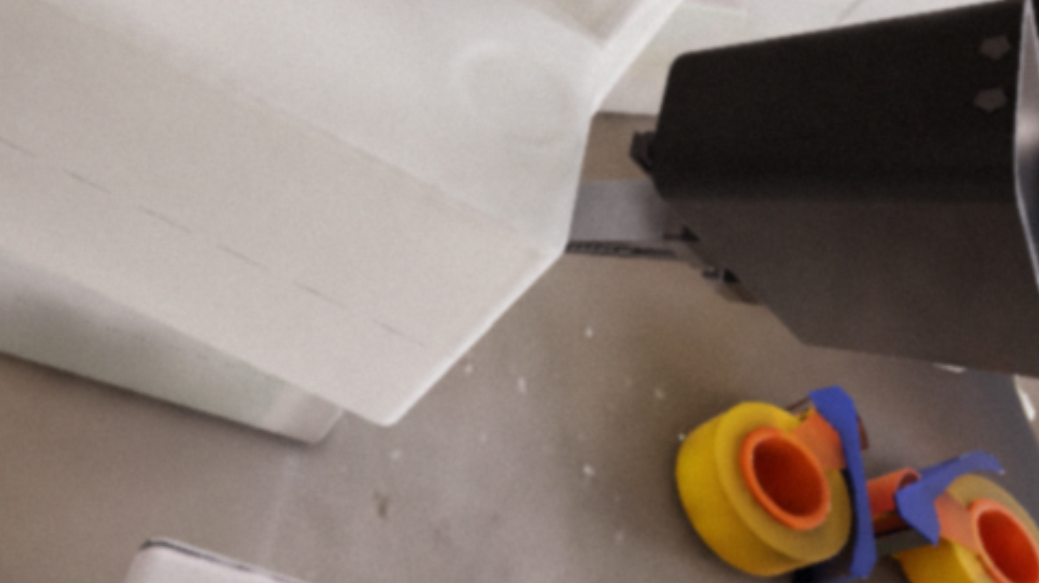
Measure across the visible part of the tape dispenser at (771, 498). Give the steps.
Actual size ≈ 13.7 cm
Opposite edges: (688, 514), (864, 481)
Size in pixels = √((864 − 688)² + (514 − 481)²) = 179 px
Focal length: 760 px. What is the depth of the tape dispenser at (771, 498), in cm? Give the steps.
Depth = focal length × actual size ÷ size in pixels = 760 × 13.7 ÷ 179 = 58.2 cm
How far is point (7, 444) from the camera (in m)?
0.440
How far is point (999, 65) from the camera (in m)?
0.148
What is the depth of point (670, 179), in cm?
19.0
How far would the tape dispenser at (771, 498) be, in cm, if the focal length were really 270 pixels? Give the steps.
Depth = focal length × actual size ÷ size in pixels = 270 × 13.7 ÷ 179 = 20.7 cm
